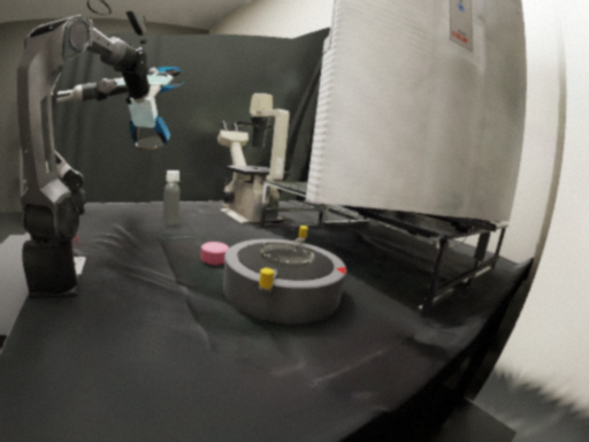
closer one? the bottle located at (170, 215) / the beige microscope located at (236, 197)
bottle
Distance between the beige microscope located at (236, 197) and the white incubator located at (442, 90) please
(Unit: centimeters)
84.8
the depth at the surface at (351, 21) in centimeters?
23.1
